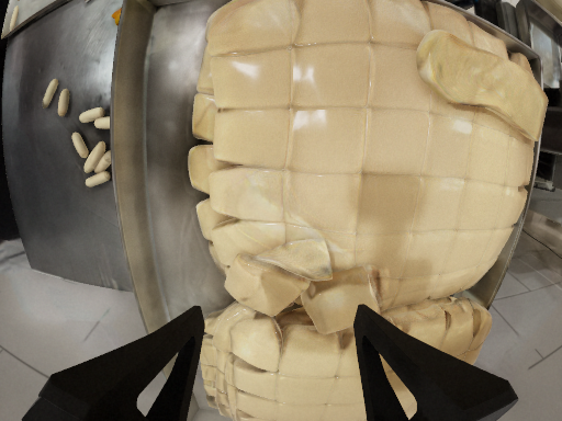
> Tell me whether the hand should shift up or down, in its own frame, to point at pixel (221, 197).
up
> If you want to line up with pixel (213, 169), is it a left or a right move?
left
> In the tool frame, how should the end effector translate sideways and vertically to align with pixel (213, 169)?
left by 5.0 cm, then up by 4.9 cm
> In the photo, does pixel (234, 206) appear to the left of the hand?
yes
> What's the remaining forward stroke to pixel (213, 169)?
9.4 cm
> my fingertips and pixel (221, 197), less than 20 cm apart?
yes
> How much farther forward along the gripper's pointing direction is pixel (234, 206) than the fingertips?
7.8 cm
